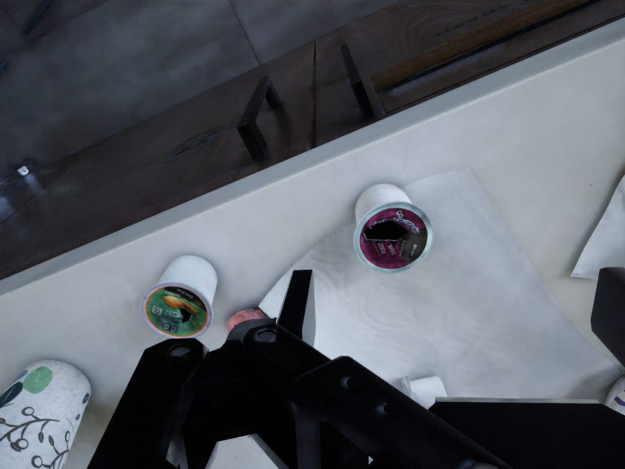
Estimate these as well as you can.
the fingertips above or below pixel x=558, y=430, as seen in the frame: Above.
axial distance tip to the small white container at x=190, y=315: 5.8 inches.
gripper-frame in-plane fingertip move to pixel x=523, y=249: Right: 3.8 inches, down: 2.4 inches.
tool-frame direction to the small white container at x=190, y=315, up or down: Down.
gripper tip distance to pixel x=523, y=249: 8.9 inches.
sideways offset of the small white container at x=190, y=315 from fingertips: Left: 5.6 inches.
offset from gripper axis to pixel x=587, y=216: Right: 5.4 inches, down: 1.3 inches.
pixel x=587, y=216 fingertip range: 9.4 inches.
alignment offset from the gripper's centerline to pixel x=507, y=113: Right: 2.7 inches, up: 1.5 inches.
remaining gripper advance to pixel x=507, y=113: 7.0 inches.
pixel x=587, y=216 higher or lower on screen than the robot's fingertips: Higher.
